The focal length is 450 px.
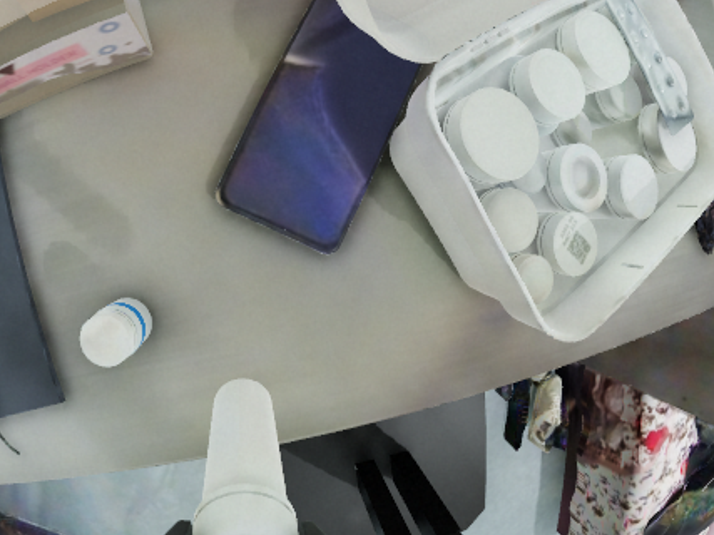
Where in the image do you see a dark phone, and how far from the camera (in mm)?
(325, 66), 240 mm

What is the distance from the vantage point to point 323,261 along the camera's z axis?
0.26 metres

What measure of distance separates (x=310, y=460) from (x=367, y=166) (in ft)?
3.14

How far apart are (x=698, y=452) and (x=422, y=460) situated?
2.969 ft

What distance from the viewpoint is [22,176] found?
0.21 m

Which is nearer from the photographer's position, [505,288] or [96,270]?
[505,288]

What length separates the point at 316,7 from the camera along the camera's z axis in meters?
0.24

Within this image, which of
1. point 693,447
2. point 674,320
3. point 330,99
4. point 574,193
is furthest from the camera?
point 693,447

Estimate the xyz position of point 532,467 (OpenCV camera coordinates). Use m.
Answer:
(0.690, 0.706, 1.486)

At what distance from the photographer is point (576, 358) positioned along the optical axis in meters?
0.31

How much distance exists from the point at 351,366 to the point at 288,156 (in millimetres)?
128

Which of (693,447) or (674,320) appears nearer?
(674,320)

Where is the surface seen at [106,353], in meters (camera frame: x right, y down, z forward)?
(-0.119, 0.040, 0.187)

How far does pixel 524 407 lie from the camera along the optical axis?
1.38m

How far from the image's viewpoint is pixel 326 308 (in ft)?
0.85

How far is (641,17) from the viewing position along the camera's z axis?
20.9 centimetres

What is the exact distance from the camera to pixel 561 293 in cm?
22.7

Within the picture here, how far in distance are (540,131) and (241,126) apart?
161 mm
